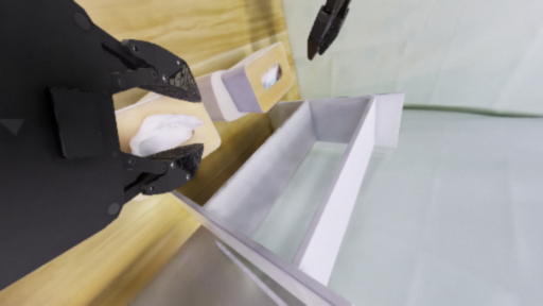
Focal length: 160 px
Input: how far between the white tissue at pixel [155, 123] and the spot at pixel [285, 4]
(in cm)
Output: 66.9
Input: Looking at this photo, what's the depth of the spot at pixel [402, 186] in cm?
Output: 37.5
Input: Which is nearer in depth, the spot at pixel [285, 4] or the tissue box at pixel [243, 84]?
Output: tissue box at pixel [243, 84]
Input: Guess how far the white tissue at pixel [155, 123] is from the lens. (in cm)
Output: 19.4
Input: How far into the scene is the spot at pixel [313, 67], counting from the camera in cm?
Output: 66.4
